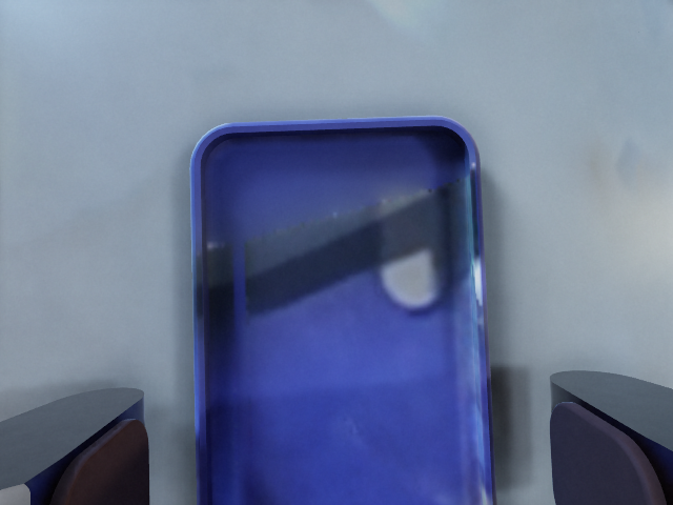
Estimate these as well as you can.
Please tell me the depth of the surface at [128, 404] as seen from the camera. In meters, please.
~0.086 meters.
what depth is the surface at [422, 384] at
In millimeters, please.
~109 millimeters.
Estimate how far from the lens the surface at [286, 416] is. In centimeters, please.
~10.9 centimeters.
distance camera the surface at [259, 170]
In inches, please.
~4.4 inches.
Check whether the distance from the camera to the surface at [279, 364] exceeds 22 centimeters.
No.
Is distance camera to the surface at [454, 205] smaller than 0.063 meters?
No.
